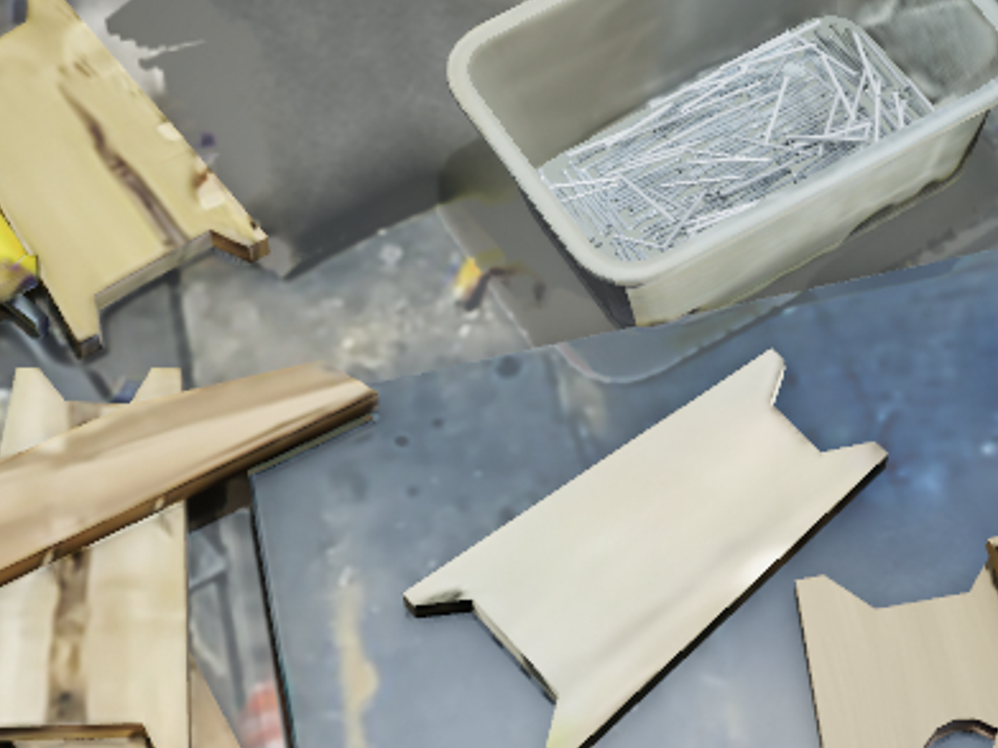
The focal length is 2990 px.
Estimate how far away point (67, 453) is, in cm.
103.0
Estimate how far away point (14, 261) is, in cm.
108.3
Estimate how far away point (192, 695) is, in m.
1.005
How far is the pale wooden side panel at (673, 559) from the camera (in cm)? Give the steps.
True size ≈ 7.1 cm
Edge pixels: (588, 469), (727, 617)
Size in the image = √((727 − 588)² + (617 − 469)²) = 203 px
Depth = focal length × true size ÷ size in the image = 2990 × 7.1 ÷ 203 = 104.6 cm
